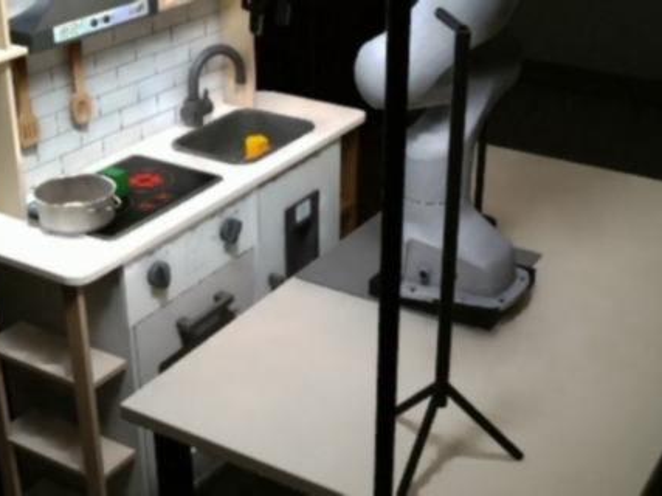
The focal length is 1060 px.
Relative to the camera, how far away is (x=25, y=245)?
60.11 inches

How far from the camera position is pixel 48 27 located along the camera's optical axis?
1.504m

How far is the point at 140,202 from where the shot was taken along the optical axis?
1.654 m

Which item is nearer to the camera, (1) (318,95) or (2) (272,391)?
(2) (272,391)

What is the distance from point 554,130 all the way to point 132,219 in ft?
7.289

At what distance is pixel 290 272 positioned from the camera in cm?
192.7

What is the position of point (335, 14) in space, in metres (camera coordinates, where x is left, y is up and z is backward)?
(-0.015, 0.731, -3.326)

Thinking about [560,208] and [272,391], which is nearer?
[272,391]

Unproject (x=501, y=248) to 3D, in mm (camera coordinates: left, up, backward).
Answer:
(-254, -1, -1581)

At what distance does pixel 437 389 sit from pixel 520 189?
2.835 feet

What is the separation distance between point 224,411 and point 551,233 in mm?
745

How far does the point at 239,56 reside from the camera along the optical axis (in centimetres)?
197.8

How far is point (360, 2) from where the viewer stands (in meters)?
3.292

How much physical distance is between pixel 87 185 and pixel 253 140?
0.414 m

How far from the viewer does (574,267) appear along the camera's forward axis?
1739mm

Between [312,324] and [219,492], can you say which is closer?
[312,324]

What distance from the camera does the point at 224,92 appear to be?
207.3 centimetres
